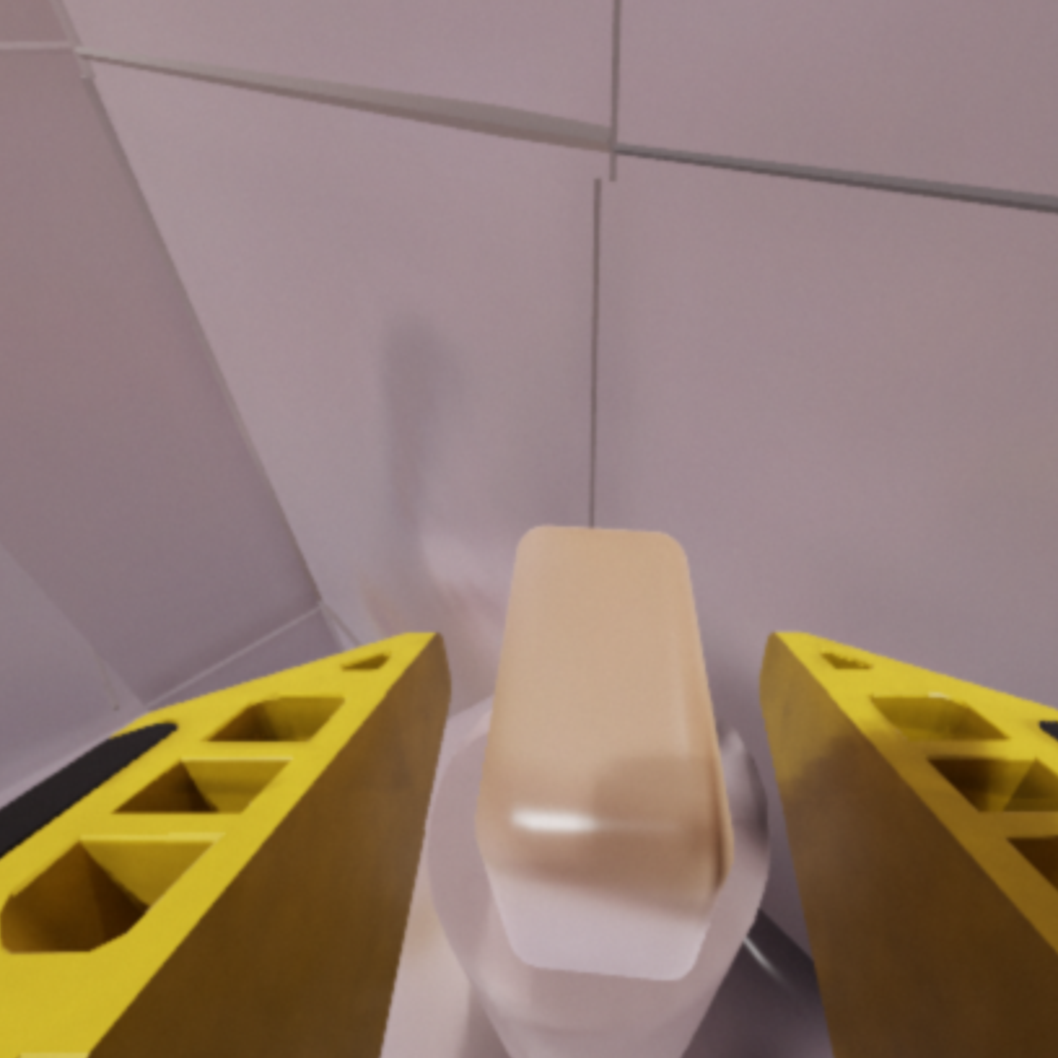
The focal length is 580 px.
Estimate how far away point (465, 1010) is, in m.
0.18
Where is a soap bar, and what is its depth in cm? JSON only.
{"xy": [631, 774], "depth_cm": 7.1}
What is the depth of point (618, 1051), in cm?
10.8
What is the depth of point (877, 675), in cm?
7.5
